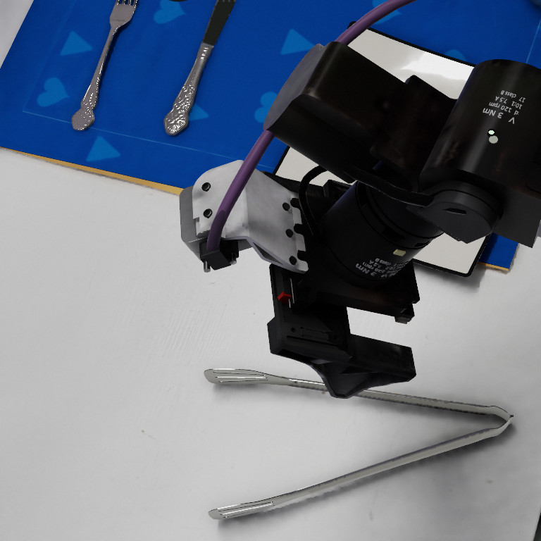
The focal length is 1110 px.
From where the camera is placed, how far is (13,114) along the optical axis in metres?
1.172

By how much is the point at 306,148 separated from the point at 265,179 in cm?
7.3

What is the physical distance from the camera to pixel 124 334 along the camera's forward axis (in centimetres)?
105.4

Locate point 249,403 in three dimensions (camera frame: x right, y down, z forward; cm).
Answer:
(-2.0, 12.1, 100.7)

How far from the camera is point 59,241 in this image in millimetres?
1106

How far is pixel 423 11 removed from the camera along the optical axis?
114.0 cm

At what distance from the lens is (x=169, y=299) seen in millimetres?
1061

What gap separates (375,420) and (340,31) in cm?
41.6

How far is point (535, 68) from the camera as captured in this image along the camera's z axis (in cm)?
54.7

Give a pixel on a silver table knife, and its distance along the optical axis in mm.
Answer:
[180,110], 1134 mm

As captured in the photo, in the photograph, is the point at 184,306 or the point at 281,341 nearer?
the point at 281,341

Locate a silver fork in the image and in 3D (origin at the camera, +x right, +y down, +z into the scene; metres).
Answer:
[118, 20], at (-0.164, -0.269, 1.192)

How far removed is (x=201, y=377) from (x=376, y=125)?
0.492 meters

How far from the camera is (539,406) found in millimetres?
963

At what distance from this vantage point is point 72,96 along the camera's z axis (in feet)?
3.836

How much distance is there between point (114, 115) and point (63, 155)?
68 millimetres

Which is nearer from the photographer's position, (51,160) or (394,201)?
(394,201)

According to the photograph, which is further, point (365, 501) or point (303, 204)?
point (365, 501)

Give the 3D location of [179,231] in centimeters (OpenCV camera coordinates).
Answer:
(-8.9, -3.8, 108.9)
